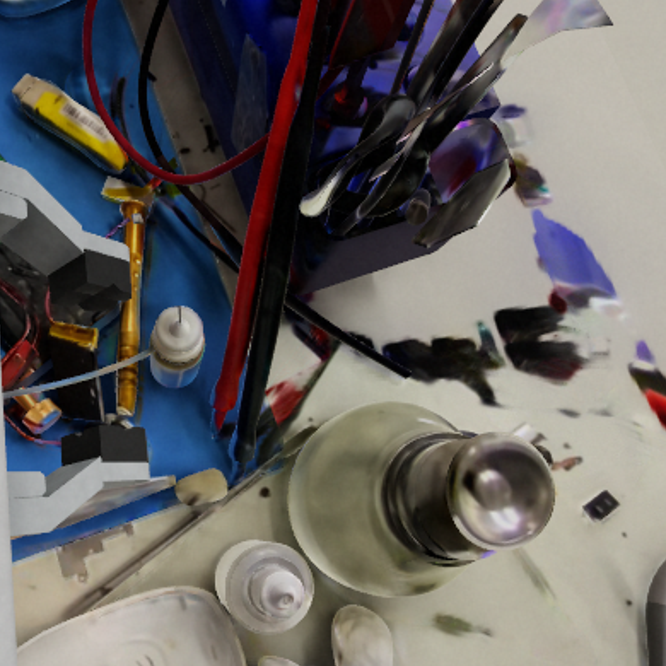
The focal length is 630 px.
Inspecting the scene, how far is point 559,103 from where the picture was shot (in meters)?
0.38

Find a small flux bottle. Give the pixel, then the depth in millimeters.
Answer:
(171, 376), 253 millimeters

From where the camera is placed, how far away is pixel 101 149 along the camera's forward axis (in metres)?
0.29

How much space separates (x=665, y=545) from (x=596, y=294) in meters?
0.13

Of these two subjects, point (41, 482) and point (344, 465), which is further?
point (344, 465)

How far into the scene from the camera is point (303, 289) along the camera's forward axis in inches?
10.50

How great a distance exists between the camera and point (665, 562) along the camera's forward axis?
1.051 ft

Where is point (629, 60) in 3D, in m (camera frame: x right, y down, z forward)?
(0.151, -0.141, 0.398)

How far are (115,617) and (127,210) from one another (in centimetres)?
17.7

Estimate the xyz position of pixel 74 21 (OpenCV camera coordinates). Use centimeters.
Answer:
(-12.9, -15.1, 31.6)

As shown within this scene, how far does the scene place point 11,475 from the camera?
0.12 metres

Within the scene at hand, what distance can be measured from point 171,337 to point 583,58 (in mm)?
287

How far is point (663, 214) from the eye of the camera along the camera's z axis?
0.38 m

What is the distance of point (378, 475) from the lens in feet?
0.73

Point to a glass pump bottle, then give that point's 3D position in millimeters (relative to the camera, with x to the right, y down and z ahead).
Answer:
(354, 467), at (7, 51, 237)

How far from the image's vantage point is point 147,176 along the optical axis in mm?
304

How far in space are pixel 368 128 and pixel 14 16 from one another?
0.22 meters

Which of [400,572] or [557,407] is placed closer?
[400,572]

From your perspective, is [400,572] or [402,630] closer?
[400,572]
